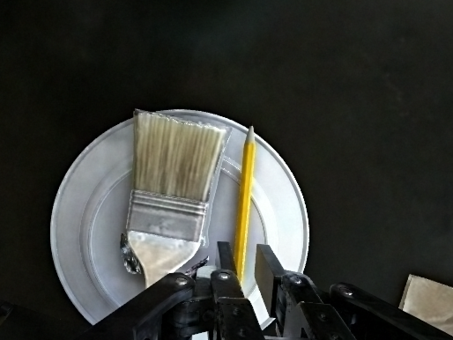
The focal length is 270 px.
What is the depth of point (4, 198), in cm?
20.2
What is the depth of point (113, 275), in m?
0.194
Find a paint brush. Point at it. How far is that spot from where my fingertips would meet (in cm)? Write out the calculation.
Where the fingertips would meet: at (241, 258), depth ≈ 16.4 cm
Paint brush: at (162, 144), depth ≈ 17.0 cm
Forward = object depth - fingertip depth = 17.0 - 16.4 = 0.6 cm
Right of the fingertips ≈ -4.8 cm
Down from the fingertips ≈ -6.8 cm
Distance = sqrt(forward^2 + right^2 + down^2) = sqrt(0.6^2 + (-4.8)^2 + (-6.8)^2) = 8.3 cm
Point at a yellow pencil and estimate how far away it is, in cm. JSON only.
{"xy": [247, 190], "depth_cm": 17.8}
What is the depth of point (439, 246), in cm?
20.3
